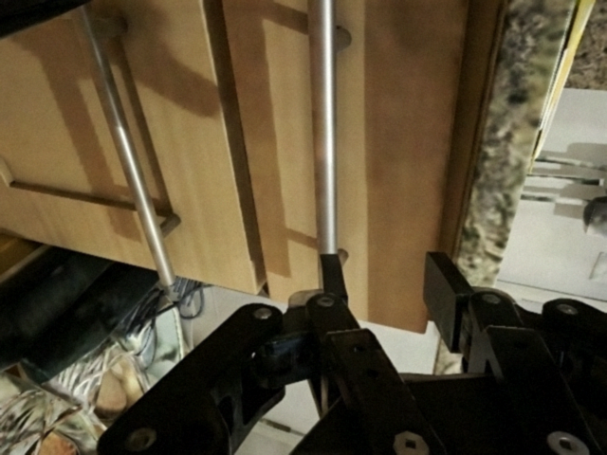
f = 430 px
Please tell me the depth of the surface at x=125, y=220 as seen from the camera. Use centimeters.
32.8 centimeters.

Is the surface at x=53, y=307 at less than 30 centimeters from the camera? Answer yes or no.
No.

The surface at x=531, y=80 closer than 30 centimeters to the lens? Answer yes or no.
Yes.

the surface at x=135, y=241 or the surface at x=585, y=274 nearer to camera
The surface at x=135, y=241.

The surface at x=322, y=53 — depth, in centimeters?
17.0 centimeters.

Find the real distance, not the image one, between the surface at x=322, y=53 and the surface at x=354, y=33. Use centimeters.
3.1 centimeters.

